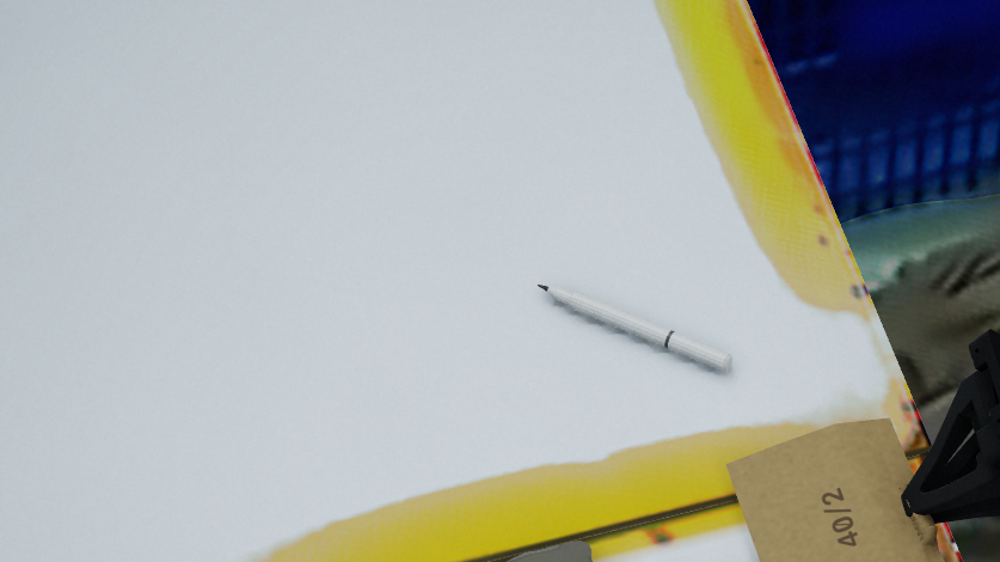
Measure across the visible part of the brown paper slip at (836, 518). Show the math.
Actual span ≈ 8.2 cm
Edge pixels: (755, 547), (900, 496)
Apparent span = √((900 - 755)² + (547 - 496)²) = 154 px
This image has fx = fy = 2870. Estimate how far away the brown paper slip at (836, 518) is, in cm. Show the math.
Depth = focal length × actual span / apparent span = 2870 × 8.2 / 154 = 152.8 cm
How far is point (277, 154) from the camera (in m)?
1.791
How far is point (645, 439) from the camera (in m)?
1.654
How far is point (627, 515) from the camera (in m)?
1.625
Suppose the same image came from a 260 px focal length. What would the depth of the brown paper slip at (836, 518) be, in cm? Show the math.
Depth = focal length × actual span / apparent span = 260 × 8.2 / 154 = 13.8 cm
